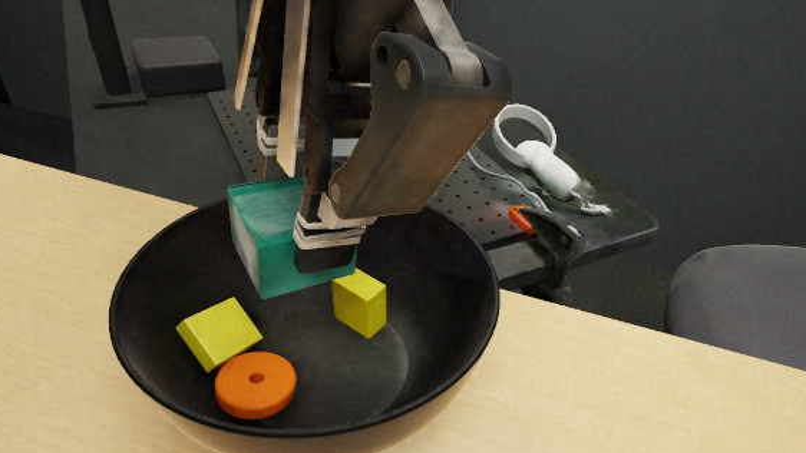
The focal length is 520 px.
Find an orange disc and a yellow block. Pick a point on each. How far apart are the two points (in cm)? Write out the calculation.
Orange disc: at (240, 386), depth ≈ 24.9 cm
Yellow block: at (231, 330), depth ≈ 26.8 cm
Difference in the image plane ≈ 2.7 cm
Depth difference = 26.8 - 24.9 = 1.9 cm
Distance = √(difference in the image plane² + depth difference²) = √(2.7² + 1.9²) = 3.3 cm
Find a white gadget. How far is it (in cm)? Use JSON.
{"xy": [548, 174], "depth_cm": 66.3}
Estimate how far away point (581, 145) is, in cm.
191.9
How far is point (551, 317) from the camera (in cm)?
33.7
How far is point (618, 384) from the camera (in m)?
0.298
